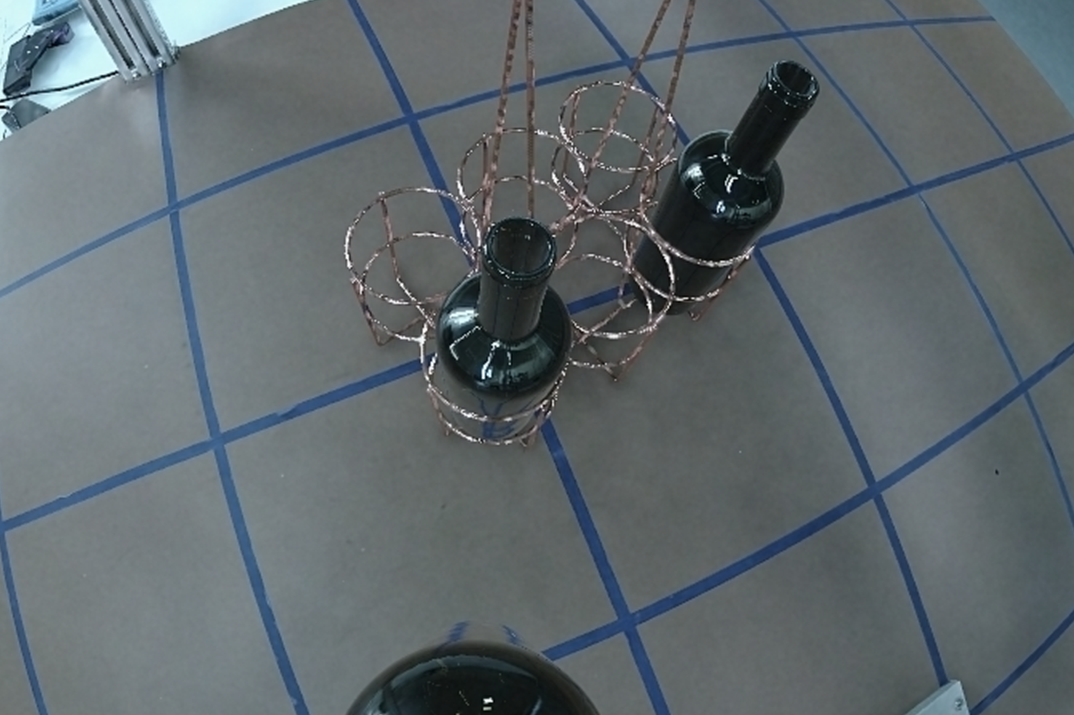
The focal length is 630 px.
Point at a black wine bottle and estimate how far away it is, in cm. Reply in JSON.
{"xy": [520, 357], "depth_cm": 29.9}
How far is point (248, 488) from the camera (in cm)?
45.7
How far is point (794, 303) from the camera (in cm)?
50.4
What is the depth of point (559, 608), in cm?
42.9
